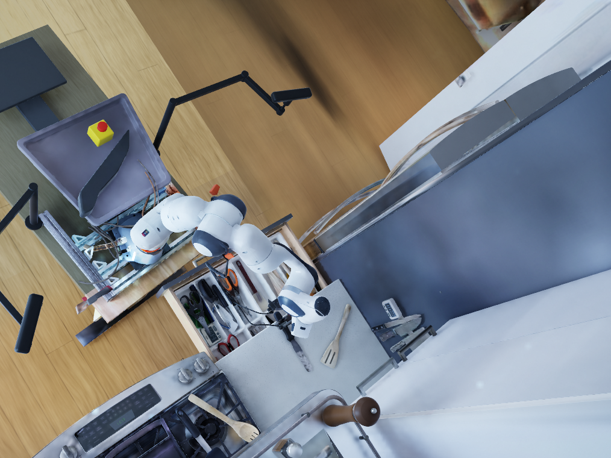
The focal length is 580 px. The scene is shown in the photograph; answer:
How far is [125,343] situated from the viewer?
295.3 cm

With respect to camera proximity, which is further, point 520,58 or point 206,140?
point 206,140

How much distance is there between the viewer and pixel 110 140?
2269 millimetres

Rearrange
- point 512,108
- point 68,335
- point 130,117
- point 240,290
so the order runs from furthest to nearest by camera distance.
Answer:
point 68,335
point 240,290
point 130,117
point 512,108

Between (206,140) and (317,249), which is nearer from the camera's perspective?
(317,249)

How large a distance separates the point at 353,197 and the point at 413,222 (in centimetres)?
84.3

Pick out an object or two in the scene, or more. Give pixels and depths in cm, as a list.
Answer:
- cabinet door (476, 369): 140.7 cm
- black handled scissors (201, 316): 236.1 cm
- open kitchen drawer (199, 341): 229.9 cm

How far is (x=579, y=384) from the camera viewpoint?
101.1 cm

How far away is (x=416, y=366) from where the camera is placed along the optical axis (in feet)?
5.835

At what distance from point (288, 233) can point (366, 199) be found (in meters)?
0.548

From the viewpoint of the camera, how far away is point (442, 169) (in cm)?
183.5

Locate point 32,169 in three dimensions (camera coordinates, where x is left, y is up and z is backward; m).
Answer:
(1.096, 0.241, -2.310)

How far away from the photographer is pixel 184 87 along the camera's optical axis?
3594 mm

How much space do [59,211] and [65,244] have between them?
0.516 feet

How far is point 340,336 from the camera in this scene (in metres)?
2.453

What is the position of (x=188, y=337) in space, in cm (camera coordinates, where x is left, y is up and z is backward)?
(62.9, -58.1, -309.4)

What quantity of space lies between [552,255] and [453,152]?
18.16 inches

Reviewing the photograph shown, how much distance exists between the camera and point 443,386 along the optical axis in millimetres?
1440
